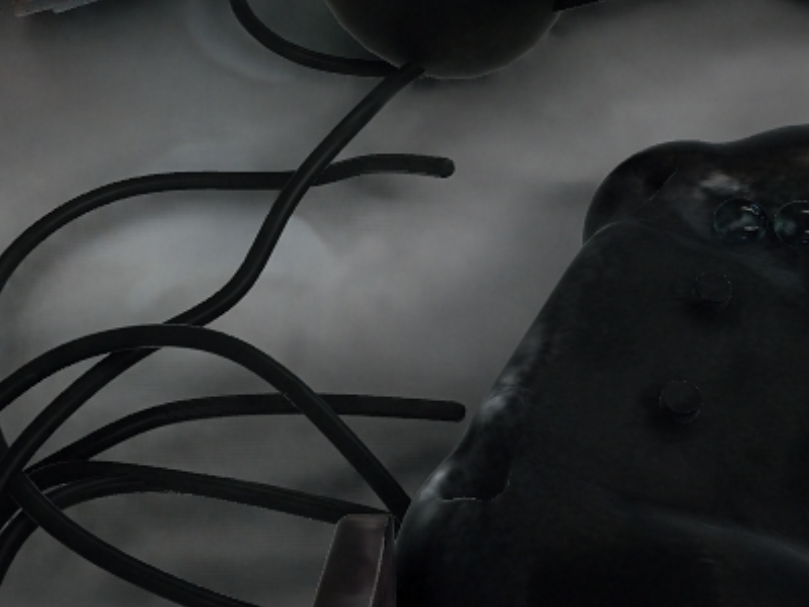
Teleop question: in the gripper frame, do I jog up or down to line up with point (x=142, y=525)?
down

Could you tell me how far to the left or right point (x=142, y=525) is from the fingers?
93 mm to the left

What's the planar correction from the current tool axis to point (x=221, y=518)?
79 mm to the left, 17 mm down

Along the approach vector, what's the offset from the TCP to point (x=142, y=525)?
45 mm

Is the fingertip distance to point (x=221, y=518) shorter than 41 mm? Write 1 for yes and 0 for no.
0

